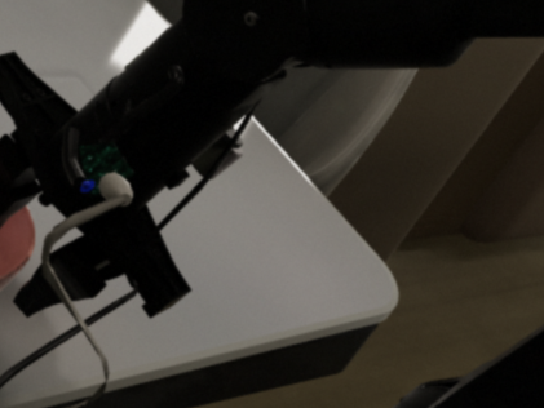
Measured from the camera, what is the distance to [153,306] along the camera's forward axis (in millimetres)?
798

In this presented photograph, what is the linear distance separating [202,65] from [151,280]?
126 mm

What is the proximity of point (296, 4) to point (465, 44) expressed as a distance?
76mm

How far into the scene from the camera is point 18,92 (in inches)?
31.98

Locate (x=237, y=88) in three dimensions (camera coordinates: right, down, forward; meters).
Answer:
(-0.016, -0.054, 0.730)

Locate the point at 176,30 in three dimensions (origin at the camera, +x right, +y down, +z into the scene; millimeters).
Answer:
(-45, -81, 739)

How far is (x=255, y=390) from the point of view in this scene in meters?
1.082

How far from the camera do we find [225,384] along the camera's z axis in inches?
41.09

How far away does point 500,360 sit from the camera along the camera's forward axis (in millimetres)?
699

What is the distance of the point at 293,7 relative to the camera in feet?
2.277

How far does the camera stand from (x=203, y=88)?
0.732 metres

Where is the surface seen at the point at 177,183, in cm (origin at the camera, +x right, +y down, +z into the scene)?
(-4.7, -1.0, 78.2)

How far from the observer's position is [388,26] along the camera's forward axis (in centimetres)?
67.6

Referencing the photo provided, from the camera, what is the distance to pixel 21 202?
0.832 m
